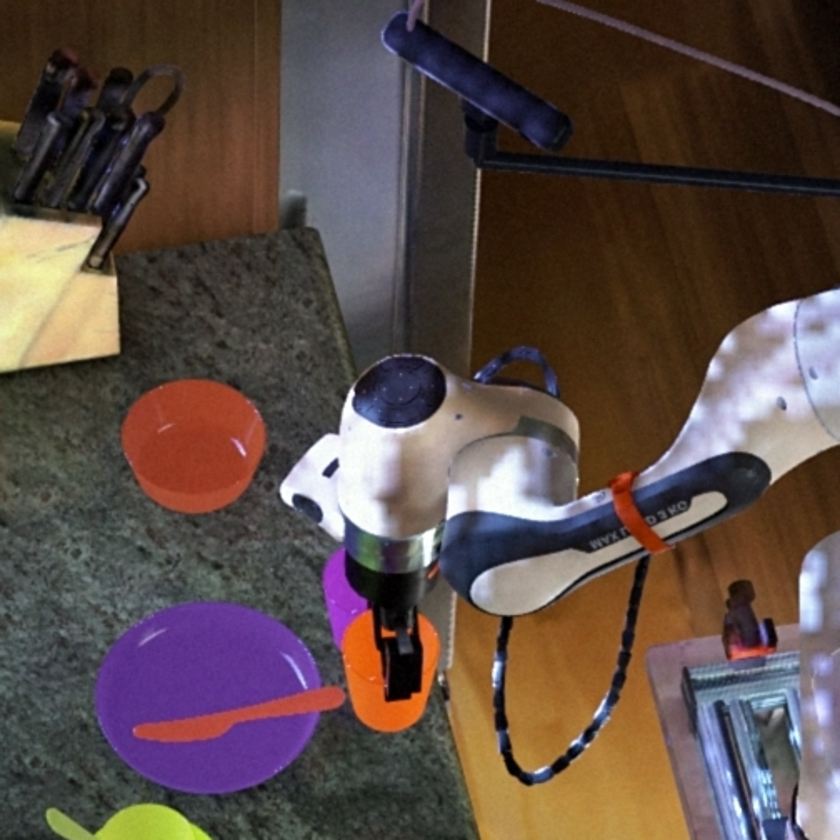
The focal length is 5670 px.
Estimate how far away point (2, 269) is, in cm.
469.9
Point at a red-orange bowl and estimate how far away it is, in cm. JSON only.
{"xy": [174, 442], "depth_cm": 479.5}
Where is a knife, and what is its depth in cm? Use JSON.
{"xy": [34, 170], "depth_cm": 462.8}
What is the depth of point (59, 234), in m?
4.68
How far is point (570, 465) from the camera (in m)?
4.23
